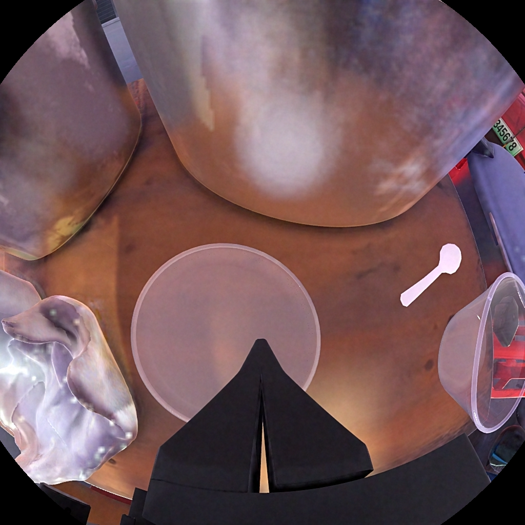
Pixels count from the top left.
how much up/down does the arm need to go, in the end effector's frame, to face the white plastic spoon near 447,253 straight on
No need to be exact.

Up by 1in

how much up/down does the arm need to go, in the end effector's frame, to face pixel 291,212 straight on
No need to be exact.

Up by 2in

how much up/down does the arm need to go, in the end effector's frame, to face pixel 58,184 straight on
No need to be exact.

Up by 4in

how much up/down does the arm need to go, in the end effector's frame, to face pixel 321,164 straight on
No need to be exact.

Up by 3in

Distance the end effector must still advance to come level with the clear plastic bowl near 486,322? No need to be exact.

Roughly 1in

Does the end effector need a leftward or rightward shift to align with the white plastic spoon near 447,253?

Right

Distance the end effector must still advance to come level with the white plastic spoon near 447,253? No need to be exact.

Roughly 3in

